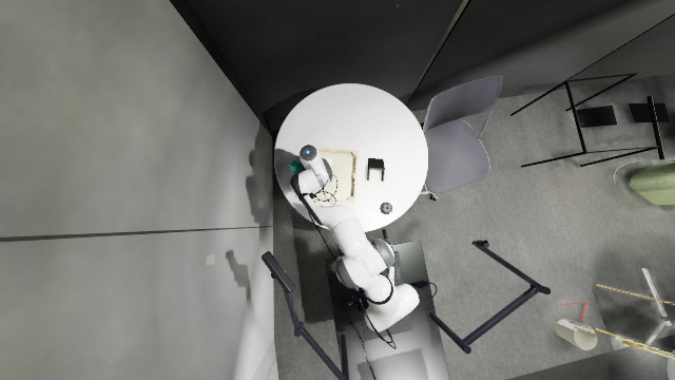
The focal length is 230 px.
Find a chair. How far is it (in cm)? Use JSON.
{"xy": [460, 152], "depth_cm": 163.0}
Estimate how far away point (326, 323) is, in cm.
220.3
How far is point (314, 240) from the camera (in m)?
2.314
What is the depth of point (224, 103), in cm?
137.9
